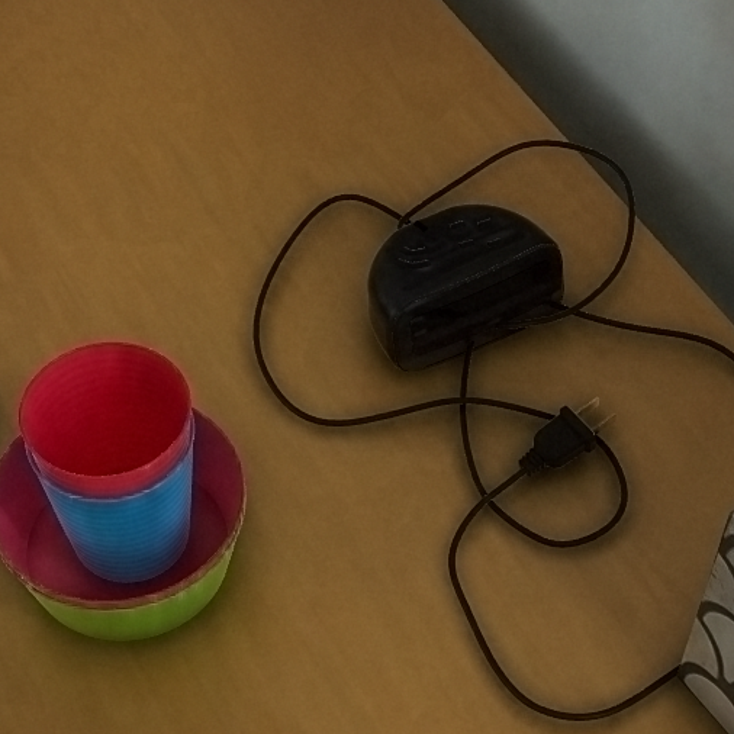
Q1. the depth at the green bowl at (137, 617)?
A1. It's about 71.9 cm away.

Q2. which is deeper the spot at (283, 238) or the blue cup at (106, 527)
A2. The spot at (283, 238) is the farther one.

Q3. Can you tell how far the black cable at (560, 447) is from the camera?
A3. Around 79.9 cm.

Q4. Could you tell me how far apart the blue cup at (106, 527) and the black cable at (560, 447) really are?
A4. 22.9 cm

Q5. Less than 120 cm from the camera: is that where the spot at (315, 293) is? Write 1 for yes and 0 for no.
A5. 1

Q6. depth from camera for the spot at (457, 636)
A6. The camera is 75.1 cm from the spot at (457, 636).

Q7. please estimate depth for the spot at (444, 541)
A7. The depth is 78.5 cm.

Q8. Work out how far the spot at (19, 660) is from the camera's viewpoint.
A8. It's roughly 74.2 cm from the lens.

